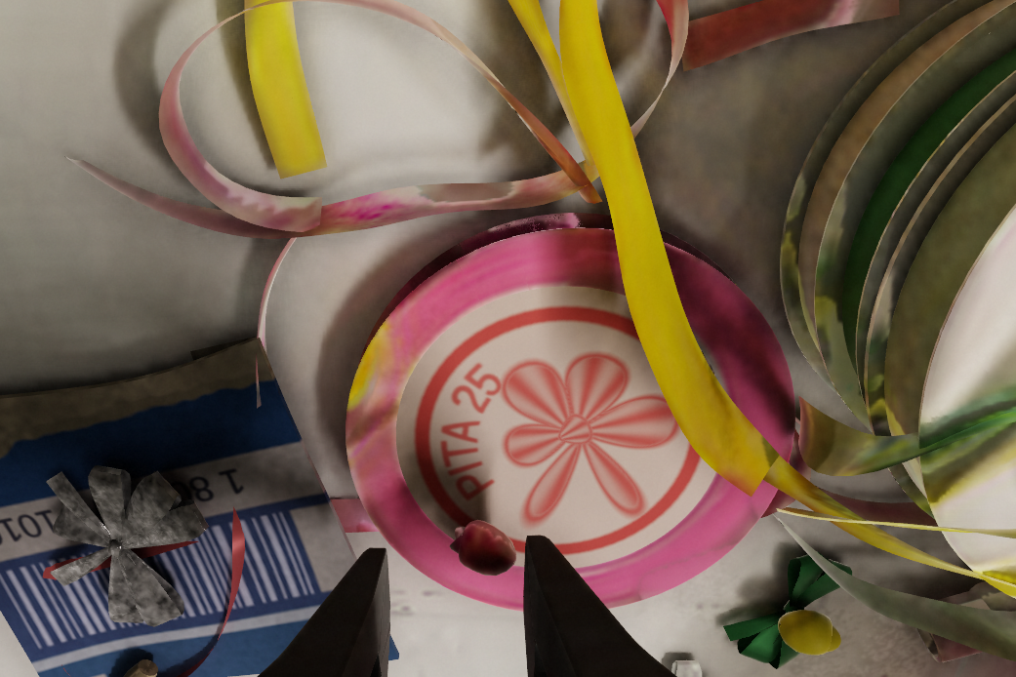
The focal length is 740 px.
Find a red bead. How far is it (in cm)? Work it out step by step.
Pixel: (484, 546)
Edge pixels: (454, 533), (514, 563)
Apparent span = √((514 − 454)² + (563 − 533)²) = 67 px
Physical span ≈ 1.0 cm
Distance from the camera = focal length × physical span / apparent span = 740 × 1.0 / 67 = 11.0 cm
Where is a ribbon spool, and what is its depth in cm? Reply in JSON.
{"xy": [928, 46], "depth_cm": 9.4}
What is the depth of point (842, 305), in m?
0.099
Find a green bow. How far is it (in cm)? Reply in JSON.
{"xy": [807, 577], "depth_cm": 13.0}
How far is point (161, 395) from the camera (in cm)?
11.6
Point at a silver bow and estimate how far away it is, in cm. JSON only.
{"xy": [156, 498], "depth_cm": 11.7}
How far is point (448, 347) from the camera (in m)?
0.108
